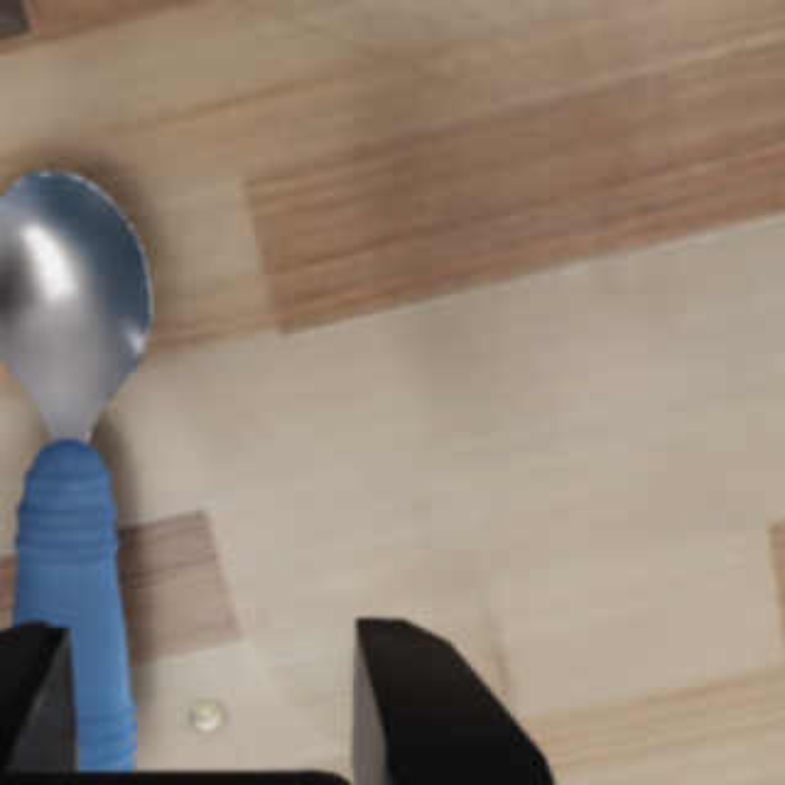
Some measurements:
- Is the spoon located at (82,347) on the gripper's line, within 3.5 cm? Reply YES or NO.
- NO.
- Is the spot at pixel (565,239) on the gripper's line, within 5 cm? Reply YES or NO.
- NO.
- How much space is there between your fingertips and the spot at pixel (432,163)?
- My estimate: 10.0 cm.
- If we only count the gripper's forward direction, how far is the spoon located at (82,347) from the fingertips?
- 6.1 cm along the approach axis.
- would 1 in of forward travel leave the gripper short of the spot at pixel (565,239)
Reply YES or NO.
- YES.
